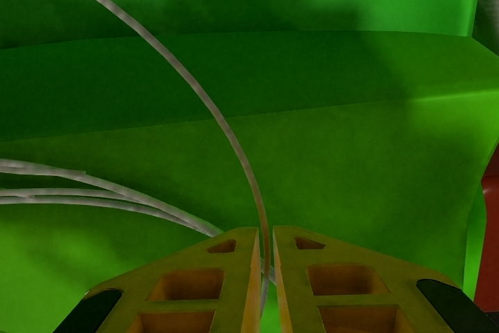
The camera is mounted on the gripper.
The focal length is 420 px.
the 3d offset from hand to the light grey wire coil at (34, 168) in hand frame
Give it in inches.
2.5 in left, 0.1 in up, 1.0 in forward.

